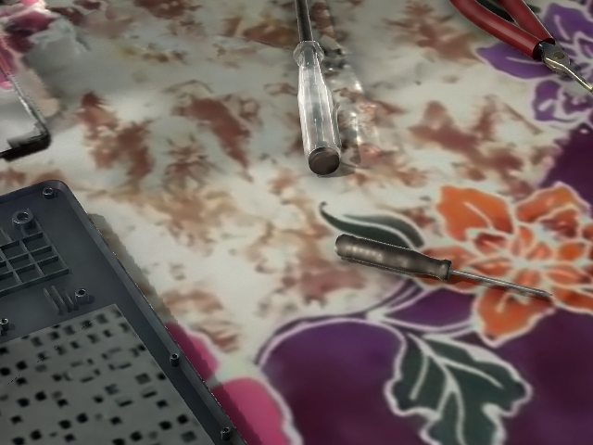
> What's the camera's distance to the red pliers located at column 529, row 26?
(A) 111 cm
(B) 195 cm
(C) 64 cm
(A) 111 cm
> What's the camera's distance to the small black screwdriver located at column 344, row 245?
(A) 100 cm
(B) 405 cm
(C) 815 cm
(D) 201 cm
(A) 100 cm
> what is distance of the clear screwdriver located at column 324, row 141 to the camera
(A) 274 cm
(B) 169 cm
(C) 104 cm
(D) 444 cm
(C) 104 cm
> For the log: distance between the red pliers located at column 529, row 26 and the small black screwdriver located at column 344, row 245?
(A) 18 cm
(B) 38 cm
(A) 18 cm
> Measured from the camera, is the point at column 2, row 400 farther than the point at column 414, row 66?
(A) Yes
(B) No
(B) No
